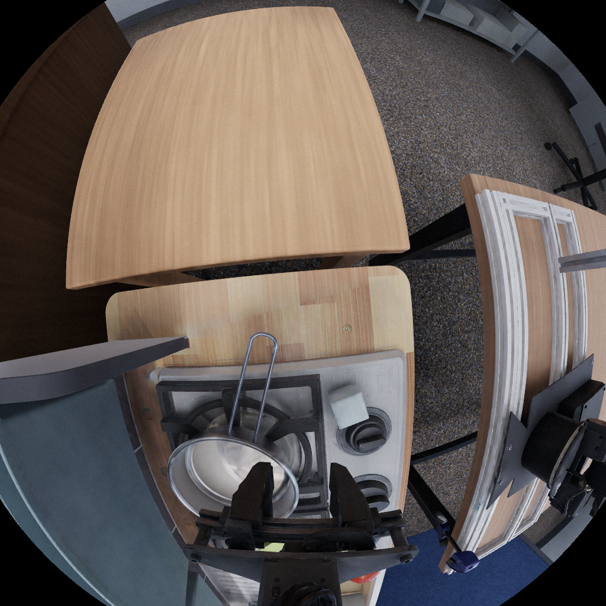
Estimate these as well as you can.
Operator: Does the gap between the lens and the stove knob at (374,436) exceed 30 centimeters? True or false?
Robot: false
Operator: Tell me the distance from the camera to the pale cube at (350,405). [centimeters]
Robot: 16.5 centimeters
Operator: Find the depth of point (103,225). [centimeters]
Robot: 22.0 centimeters
